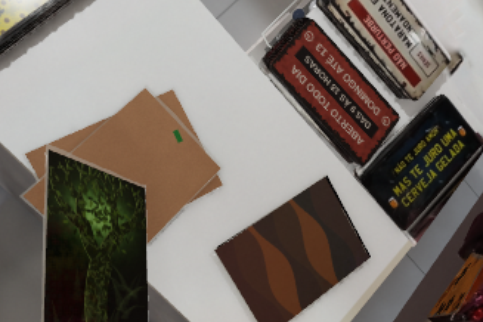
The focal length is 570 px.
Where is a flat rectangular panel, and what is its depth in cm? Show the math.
Location: (288, 242)
Opposite edges: (264, 216), (320, 298)
Apparent size = sqrt((320 - 264)**2 + (298 - 216)**2) = 99 px
True size ~ 20.7 cm
Distance = focal length * true size / apparent size = 570 * 20.7 / 99 = 119.2 cm
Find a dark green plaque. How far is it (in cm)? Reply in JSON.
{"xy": [102, 223], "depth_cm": 83.1}
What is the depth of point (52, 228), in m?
0.74
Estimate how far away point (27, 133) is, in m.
0.96
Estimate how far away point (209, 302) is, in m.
1.07
